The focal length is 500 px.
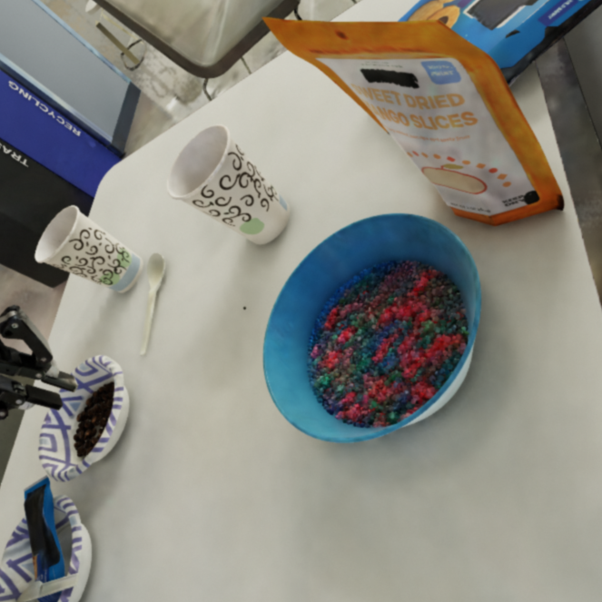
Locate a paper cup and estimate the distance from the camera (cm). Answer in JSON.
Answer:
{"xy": [221, 190], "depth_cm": 48.8}

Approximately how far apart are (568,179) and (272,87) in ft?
2.766

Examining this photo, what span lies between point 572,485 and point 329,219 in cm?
33.2

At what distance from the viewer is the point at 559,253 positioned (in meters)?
0.351

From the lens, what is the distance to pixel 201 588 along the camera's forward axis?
41.2 cm

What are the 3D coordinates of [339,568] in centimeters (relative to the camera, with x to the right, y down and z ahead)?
(2.7, 19.1, 34.7)

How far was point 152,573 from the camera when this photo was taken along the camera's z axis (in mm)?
454

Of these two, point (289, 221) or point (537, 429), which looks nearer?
point (537, 429)

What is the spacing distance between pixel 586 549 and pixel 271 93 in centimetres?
65.5

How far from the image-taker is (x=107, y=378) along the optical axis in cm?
62.7

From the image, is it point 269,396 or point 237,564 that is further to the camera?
point 269,396

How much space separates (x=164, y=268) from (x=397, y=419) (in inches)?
16.83

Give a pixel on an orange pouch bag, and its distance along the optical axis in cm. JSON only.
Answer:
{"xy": [385, 69], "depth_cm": 29.9}

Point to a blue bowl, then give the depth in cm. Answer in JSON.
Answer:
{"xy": [314, 291], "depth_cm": 42.3}

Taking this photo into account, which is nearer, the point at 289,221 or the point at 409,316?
the point at 409,316

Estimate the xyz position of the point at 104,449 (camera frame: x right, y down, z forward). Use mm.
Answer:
(-219, 166, 557)

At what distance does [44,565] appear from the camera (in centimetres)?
50.6

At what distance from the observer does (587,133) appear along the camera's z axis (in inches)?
48.20

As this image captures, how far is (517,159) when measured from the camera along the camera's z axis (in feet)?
1.063

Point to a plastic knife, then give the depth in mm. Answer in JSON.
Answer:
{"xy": [68, 583], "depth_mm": 459}

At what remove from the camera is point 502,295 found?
14.32 inches
